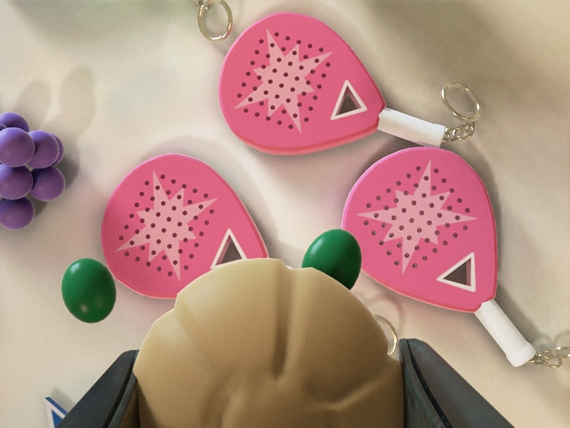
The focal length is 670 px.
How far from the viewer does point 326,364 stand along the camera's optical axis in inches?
3.30

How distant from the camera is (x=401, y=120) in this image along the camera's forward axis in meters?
0.20

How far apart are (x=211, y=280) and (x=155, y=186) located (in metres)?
0.12

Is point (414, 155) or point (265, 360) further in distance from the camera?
point (414, 155)

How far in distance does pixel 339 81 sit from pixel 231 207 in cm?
4.9

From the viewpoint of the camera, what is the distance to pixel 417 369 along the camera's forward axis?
0.09 metres

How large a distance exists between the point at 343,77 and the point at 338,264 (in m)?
0.11

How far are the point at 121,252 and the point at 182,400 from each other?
12.1 centimetres

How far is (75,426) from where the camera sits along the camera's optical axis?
0.08 m

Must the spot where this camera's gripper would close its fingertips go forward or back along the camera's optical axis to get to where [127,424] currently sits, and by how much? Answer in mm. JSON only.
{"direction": "back", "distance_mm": 20}

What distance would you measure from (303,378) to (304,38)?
0.458 ft

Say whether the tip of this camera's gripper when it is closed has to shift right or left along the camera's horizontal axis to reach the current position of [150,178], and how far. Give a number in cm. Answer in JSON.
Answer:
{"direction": "left", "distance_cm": 3.8}

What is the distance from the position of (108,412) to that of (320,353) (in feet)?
0.09

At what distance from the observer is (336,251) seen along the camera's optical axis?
0.329 ft

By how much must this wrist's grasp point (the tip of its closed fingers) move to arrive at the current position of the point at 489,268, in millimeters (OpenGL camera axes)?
(60, 10, -89)

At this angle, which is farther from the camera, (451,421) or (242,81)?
(242,81)

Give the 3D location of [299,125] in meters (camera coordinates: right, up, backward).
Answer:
(0.004, 0.026, -0.198)

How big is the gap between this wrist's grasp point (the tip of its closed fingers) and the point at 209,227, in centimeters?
10.1

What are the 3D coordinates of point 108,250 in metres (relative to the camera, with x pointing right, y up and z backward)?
(-0.052, -0.011, -0.198)

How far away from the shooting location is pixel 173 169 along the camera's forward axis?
20.0 centimetres

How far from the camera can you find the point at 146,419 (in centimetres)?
8.5

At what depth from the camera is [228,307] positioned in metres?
0.09

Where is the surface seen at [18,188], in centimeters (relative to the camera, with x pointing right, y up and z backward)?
(-7.7, 0.7, -19.3)

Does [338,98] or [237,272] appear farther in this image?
[338,98]

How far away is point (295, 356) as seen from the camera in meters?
0.08
